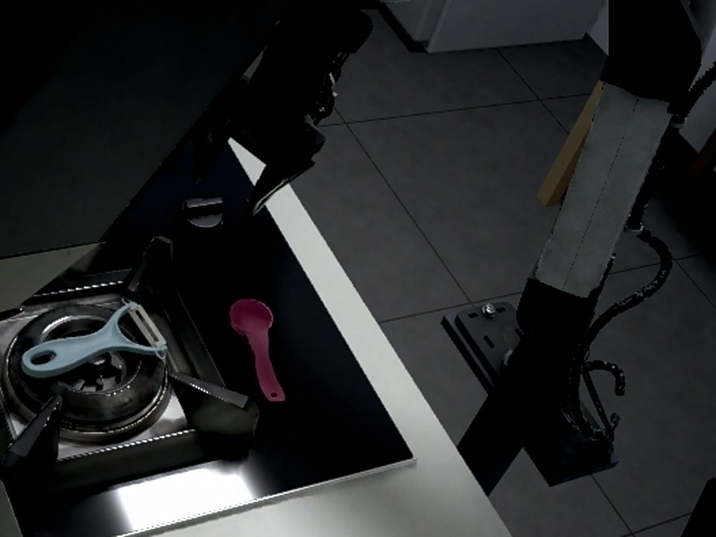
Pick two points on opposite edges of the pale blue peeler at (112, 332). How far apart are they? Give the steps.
Actual size ≈ 10.4 cm
Opposite edges: (39, 344), (155, 326)
Size in pixels = √((155 − 39)² + (344 − 326)²) = 117 px
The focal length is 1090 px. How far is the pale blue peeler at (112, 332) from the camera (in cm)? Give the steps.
Distance = focal length × actual size ÷ size in pixels = 1090 × 10.4 ÷ 117 = 96.9 cm
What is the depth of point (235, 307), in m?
1.03
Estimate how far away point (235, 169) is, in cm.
117.7
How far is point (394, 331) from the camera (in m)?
2.23
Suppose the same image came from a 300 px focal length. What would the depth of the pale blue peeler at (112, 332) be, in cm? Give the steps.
Distance = focal length × actual size ÷ size in pixels = 300 × 10.4 ÷ 117 = 26.7 cm
